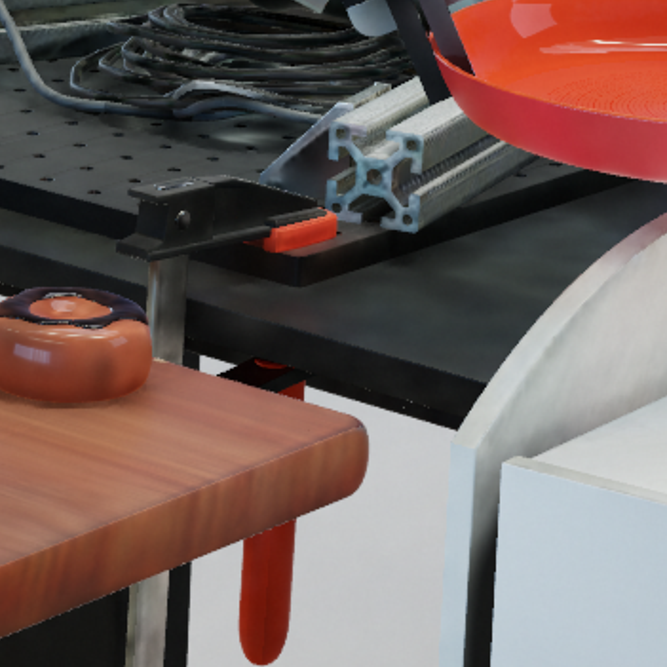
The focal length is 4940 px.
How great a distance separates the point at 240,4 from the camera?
7.352 ft

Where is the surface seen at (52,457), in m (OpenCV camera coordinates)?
(-0.095, 0.042, 1.666)

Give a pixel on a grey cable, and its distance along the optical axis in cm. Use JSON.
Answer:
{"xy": [23, 57], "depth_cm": 211.6}

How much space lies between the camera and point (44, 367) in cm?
171.4

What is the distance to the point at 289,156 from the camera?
1985 millimetres

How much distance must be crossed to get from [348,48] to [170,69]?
0.076 m

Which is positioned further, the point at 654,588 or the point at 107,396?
the point at 107,396

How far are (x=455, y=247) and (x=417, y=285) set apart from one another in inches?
2.31

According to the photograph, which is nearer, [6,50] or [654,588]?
[654,588]

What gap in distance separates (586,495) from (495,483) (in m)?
0.040

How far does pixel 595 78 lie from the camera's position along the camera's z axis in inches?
60.01

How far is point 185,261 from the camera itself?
188.0 centimetres

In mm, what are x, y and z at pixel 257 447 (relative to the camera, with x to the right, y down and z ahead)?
(-26, 39, 1686)

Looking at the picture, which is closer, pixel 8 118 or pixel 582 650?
pixel 582 650

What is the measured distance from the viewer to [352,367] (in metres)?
1.844

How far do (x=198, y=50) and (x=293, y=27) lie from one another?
0.051 meters

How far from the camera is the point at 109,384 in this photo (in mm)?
1720

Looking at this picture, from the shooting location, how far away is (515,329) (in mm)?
1872
